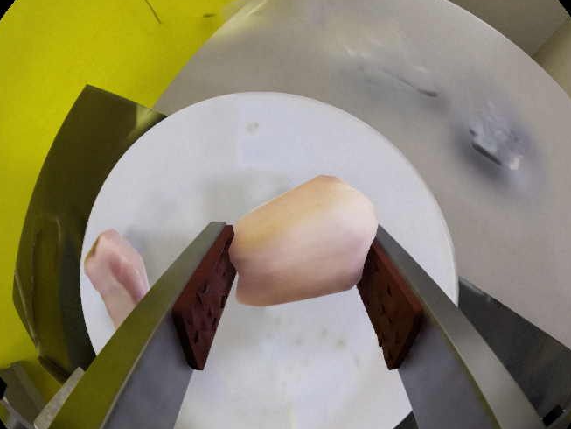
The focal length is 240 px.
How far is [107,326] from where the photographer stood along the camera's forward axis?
0.434 feet

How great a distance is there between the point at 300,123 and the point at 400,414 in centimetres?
18.8

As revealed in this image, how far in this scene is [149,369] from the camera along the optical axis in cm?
2.4

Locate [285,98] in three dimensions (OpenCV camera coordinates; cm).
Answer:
(0.0, -7.0, 13.3)

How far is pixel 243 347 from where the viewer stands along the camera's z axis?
0.132 metres

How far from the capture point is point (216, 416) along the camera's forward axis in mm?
121

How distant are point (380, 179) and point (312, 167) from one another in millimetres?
39

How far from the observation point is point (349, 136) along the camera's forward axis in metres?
0.128

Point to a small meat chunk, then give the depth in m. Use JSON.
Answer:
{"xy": [323, 258], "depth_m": 0.054}

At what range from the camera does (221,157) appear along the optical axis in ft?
0.474

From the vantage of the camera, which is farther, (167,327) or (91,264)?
(91,264)

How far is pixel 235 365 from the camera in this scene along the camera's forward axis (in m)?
0.131

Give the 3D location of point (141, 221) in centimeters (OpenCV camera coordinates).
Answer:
(-10.1, 0.5, 14.8)

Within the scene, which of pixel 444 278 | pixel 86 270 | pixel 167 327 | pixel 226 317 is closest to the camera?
pixel 167 327

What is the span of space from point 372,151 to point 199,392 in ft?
0.636

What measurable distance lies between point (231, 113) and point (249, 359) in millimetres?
154

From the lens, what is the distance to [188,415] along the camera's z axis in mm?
118

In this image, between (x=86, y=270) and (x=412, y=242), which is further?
(x=412, y=242)
